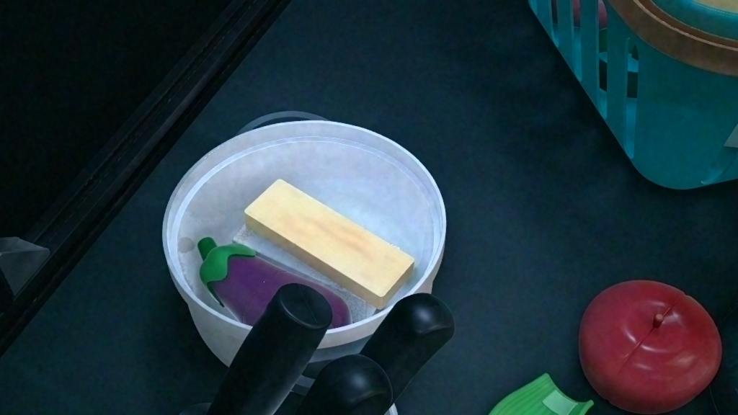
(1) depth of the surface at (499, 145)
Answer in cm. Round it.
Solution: 48 centimeters.
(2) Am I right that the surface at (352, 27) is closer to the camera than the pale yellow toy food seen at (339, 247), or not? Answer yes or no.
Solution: No.
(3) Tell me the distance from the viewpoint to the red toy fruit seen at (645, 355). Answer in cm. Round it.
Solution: 35 centimeters.
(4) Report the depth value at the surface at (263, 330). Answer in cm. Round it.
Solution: 20 centimeters.
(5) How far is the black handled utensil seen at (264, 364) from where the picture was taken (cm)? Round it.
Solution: 21 centimeters.
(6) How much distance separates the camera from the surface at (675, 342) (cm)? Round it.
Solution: 35 centimeters.
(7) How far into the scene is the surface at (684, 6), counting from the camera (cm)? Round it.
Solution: 35 centimeters.
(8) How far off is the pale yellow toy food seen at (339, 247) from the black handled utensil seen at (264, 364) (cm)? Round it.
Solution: 19 centimeters.
